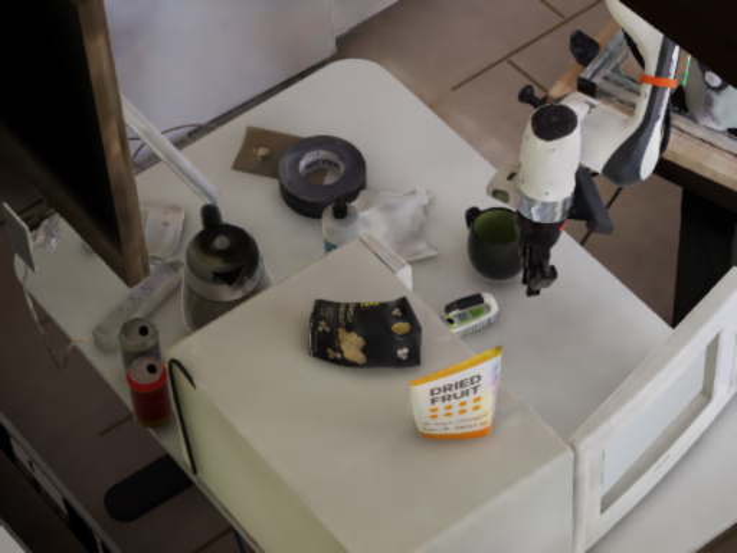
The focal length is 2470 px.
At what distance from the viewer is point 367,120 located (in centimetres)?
445.0

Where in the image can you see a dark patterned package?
(382,347)

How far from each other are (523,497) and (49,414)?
166.1 cm

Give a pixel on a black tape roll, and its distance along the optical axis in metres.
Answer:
(294, 173), 4.309 metres

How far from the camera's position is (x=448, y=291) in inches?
164.97

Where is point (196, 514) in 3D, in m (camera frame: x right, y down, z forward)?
(-0.336, 0.465, 4.827)

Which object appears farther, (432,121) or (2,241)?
(2,241)

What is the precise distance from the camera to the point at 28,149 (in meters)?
3.742

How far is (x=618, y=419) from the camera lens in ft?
11.936

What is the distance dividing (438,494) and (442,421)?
0.346 ft

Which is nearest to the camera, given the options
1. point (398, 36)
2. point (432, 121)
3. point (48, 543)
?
point (432, 121)

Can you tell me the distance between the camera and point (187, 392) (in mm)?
3756

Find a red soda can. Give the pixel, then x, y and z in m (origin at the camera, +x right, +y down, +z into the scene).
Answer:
[154,401], at (-0.343, 0.200, 3.970)

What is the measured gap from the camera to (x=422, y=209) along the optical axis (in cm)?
423.0

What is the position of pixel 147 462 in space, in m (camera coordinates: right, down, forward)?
(-0.439, 0.370, 4.911)

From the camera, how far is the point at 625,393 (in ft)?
11.975

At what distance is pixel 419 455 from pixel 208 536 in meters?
1.281

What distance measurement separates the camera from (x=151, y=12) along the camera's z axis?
16.560ft

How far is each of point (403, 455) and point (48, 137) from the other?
0.699 m

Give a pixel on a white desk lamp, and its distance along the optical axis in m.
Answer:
(176,157), 4.118 m

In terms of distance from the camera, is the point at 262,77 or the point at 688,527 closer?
the point at 688,527
